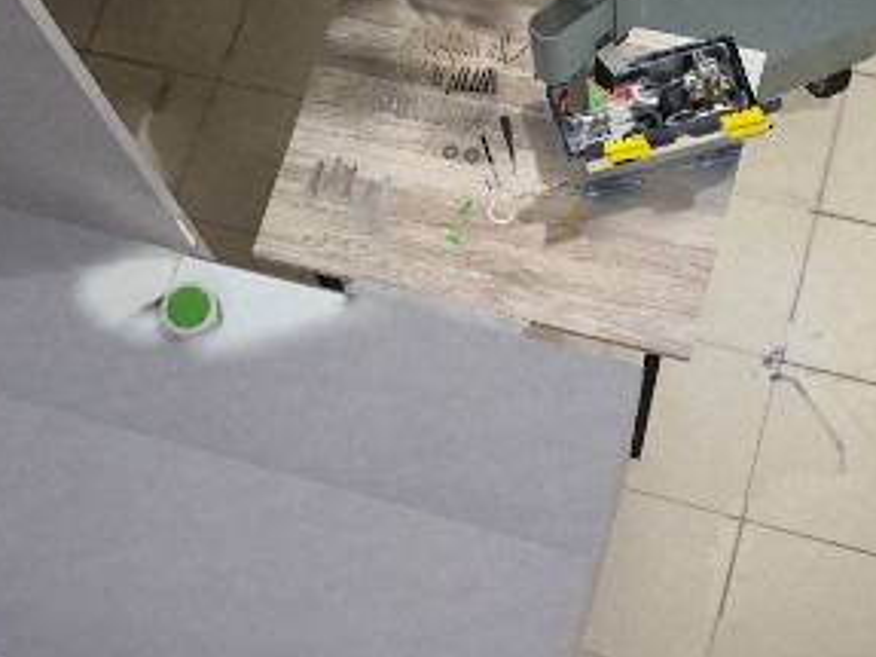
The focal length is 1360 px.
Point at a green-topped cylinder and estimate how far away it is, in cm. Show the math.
Pixel: (199, 307)
Edges: (190, 281), (190, 339)
Size in the image = 339 - 281 = 58 px
True size ≈ 7.4 cm
Depth = focal length × true size / size in the image = 1360 × 7.4 / 58 = 173.5 cm
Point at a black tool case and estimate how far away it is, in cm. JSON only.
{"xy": [621, 151], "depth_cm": 157.5}
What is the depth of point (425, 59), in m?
1.881
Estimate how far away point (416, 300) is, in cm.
176.7
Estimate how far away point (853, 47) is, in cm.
232.9
